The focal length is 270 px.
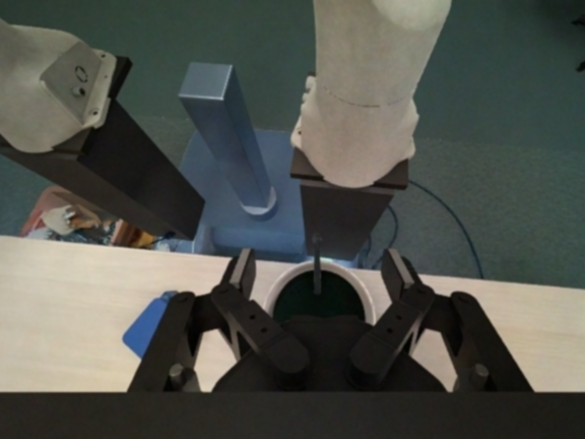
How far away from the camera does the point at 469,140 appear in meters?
1.211

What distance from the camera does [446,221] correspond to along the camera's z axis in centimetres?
108.4

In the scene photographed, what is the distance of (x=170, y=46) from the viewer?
1567 mm

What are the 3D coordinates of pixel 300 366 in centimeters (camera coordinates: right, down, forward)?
(0.3, 4.9, 9.1)

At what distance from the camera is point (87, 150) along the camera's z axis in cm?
45.3

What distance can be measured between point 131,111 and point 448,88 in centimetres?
159.6

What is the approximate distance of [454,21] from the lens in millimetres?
1493

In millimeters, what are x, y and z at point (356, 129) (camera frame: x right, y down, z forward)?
(72, -99, 297)

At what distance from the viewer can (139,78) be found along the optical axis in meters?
1.491

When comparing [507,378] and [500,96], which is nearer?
[507,378]

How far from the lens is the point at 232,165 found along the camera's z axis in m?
0.642

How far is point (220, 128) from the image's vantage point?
52.0 centimetres

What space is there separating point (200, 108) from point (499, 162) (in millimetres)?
1279

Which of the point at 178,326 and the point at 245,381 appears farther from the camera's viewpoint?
the point at 178,326

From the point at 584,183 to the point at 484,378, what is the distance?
1563 mm

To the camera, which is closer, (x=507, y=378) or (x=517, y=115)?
(x=507, y=378)

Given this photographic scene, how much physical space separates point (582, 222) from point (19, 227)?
91.94 inches
